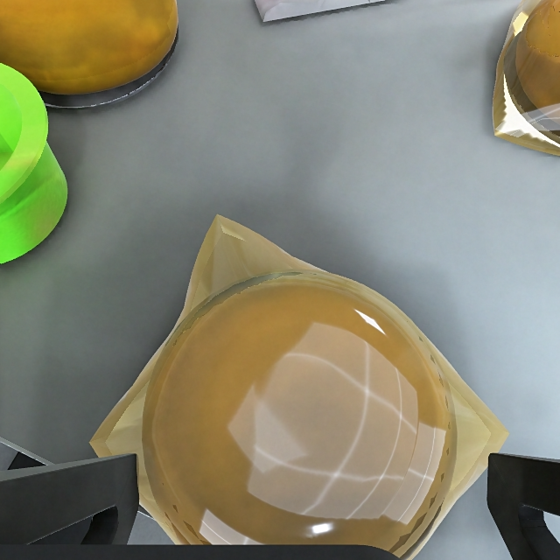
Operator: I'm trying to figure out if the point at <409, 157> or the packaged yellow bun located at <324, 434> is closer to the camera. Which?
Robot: The packaged yellow bun located at <324, 434>.
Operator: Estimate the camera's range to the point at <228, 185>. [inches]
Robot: 6.9 in.
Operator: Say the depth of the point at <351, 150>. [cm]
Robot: 18.4 cm.
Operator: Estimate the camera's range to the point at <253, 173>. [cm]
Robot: 17.9 cm.
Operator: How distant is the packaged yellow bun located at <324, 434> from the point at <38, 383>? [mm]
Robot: 98 mm.
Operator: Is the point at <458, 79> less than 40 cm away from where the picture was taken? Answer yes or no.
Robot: Yes.
